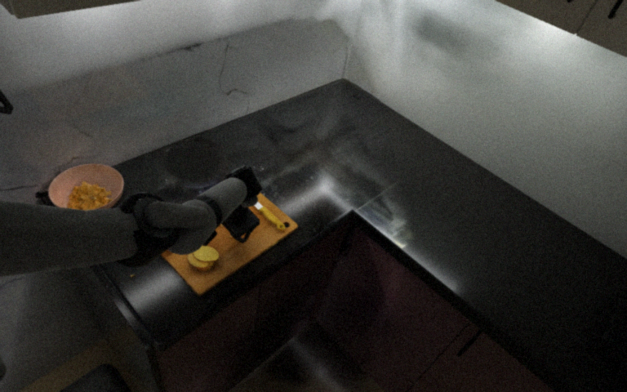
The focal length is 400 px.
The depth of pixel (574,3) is 0.797 meters.
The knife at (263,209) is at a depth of 1.126 meters.
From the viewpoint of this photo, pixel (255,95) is 1.423 meters away.
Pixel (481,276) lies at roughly 1.110 meters from the camera.
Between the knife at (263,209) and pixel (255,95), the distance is 0.496 meters.
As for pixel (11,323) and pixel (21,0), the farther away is pixel (11,323).
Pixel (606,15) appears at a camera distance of 0.769 meters.
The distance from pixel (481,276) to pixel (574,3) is 0.678 meters.
